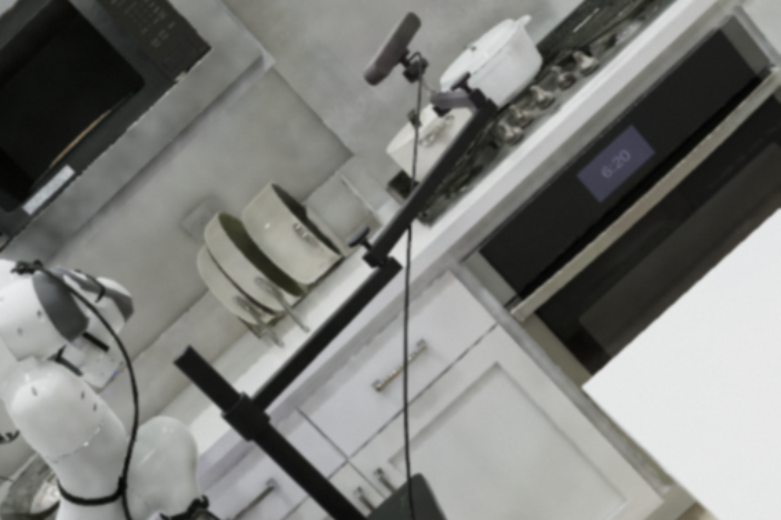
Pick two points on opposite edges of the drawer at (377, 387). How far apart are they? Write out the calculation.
Real size ≈ 16.1 cm
Endpoints: (350, 358), (399, 410)
Size in the image = sqrt((399 - 350)^2 + (410 - 358)^2) = 71 px
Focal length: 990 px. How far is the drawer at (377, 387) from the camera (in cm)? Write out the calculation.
Distance = focal length * real size / size in the image = 990 * 16.1 / 71 = 224.5 cm
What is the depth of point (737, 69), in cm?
207.9
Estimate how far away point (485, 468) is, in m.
2.21
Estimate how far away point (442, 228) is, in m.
2.09
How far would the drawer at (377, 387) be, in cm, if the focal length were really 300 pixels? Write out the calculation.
Distance = focal length * real size / size in the image = 300 * 16.1 / 71 = 68.0 cm
